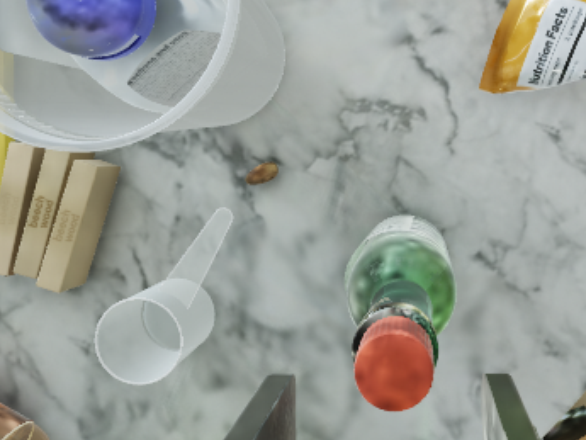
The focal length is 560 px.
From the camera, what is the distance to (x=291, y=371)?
1.177 ft

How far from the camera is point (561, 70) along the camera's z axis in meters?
0.247

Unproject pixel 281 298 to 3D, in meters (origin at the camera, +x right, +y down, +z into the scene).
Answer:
(-0.003, 0.047, 0.355)

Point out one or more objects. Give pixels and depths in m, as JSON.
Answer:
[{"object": "white measuring scoop", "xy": [129, 335], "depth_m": 0.359}, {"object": "green bottle", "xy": [398, 276], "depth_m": 0.223}]

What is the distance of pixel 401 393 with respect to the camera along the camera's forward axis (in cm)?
16.1

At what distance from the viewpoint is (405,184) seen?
1.080 ft

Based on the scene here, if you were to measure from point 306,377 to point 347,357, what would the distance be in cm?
2.8

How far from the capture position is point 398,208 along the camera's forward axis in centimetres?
33.2

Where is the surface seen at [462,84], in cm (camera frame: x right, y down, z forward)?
(10.2, -8.1, 31.4)

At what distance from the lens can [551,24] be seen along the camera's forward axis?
9.55 inches

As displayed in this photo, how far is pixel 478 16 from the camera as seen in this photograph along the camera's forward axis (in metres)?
0.307

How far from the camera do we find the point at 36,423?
399mm

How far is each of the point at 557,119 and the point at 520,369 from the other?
6.06 inches

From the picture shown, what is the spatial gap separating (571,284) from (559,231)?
0.033 metres

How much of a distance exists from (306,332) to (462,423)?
11.1cm
